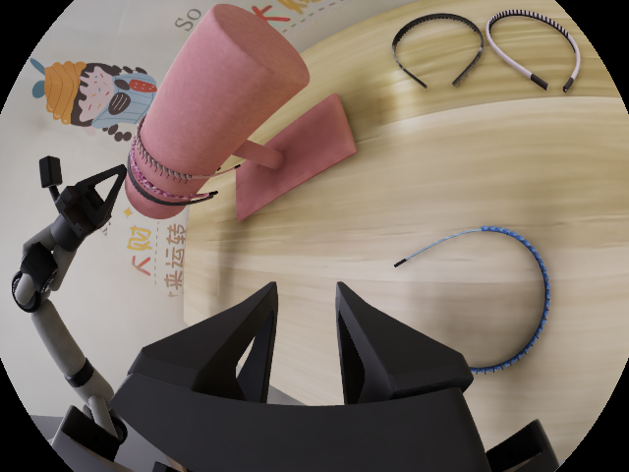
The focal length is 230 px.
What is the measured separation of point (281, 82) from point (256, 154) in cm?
15.7

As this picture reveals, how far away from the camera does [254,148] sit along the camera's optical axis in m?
0.283

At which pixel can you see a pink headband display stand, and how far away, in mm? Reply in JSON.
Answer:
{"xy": [235, 70], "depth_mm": 124}

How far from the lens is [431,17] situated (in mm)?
188

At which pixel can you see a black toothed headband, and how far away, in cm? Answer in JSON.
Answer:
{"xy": [147, 195], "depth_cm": 23.0}

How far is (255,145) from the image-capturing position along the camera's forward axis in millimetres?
285

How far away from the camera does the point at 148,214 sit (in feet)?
0.884

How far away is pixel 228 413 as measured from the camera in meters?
0.029

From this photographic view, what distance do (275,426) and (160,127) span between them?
230 millimetres

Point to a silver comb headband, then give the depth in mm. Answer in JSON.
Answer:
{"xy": [141, 145], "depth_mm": 183}

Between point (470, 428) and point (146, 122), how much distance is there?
0.938 feet

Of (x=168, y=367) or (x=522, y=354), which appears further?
(x=522, y=354)

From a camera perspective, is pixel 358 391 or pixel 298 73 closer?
pixel 358 391

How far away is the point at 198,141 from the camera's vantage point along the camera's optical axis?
0.576 ft

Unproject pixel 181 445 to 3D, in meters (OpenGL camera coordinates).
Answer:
(-0.023, -0.036, -0.023)

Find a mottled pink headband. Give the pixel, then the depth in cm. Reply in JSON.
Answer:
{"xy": [134, 166], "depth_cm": 20.2}

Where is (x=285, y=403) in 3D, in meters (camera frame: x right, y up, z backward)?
(-0.191, -1.102, -1.244)

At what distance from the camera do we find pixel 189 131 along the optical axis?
0.164 m

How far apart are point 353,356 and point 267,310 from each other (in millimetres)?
40

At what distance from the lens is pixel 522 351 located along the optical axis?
0.119 meters

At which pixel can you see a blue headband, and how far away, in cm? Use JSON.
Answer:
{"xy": [539, 259], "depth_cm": 12.3}
